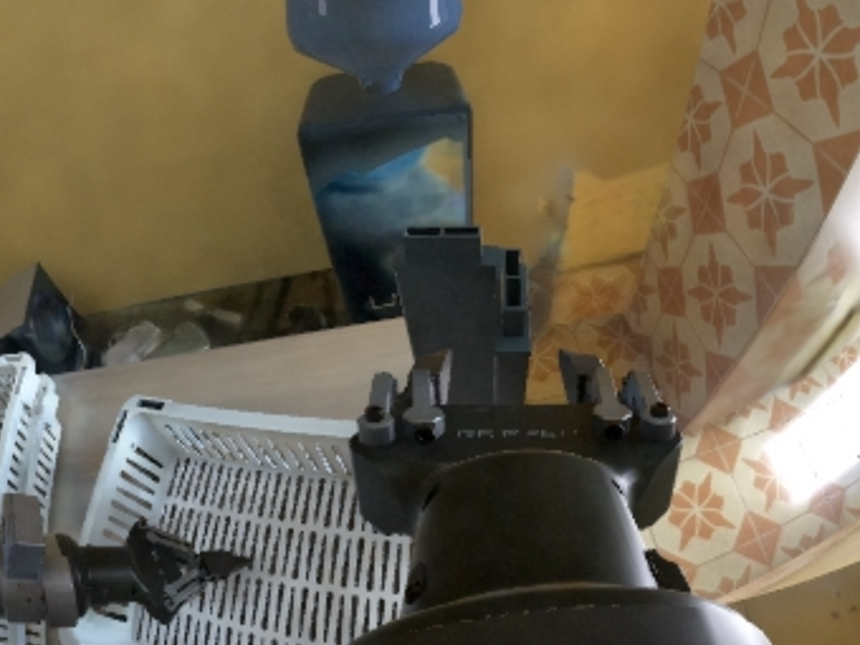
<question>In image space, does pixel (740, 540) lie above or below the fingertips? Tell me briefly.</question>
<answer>Pixel (740, 540) appears below the fingertips in the picture.</answer>
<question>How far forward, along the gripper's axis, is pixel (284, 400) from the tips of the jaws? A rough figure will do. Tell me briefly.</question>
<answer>About 24 cm.</answer>
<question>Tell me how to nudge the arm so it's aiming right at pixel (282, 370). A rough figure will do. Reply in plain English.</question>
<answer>26 cm to the left and 12 cm down to line up with pixel (282, 370).</answer>
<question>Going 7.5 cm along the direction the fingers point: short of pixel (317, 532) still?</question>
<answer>Yes.</answer>
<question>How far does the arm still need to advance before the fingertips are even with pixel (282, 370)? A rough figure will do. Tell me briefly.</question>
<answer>About 27 cm, forward only.</answer>
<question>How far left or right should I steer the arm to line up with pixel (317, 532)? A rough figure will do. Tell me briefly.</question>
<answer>17 cm to the left, more or less.</answer>
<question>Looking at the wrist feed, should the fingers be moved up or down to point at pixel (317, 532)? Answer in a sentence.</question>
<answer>Nudge it down.</answer>
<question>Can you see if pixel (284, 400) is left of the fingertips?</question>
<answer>Yes.</answer>
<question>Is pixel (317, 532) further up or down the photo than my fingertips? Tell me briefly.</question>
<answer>In the photo, pixel (317, 532) appears further down.</answer>
